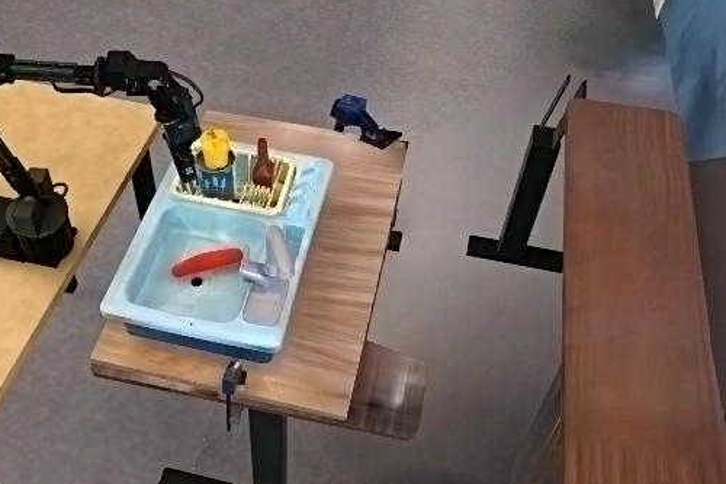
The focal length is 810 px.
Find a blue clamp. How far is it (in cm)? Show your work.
Position in the image: (375, 137)
Endpoints: (332, 107), (402, 135)
Span in the image = sqrt((402 - 332)^2 + (135 - 107)^2) = 75 px
Real span ≈ 14.3 cm
Depth = focal length * real span / span in the image = 810 * 14.3 / 75 = 154.4 cm
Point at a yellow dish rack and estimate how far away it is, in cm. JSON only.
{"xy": [285, 167], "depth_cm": 135.6}
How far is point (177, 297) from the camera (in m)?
1.245
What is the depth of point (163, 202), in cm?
129.8
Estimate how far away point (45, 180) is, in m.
1.307
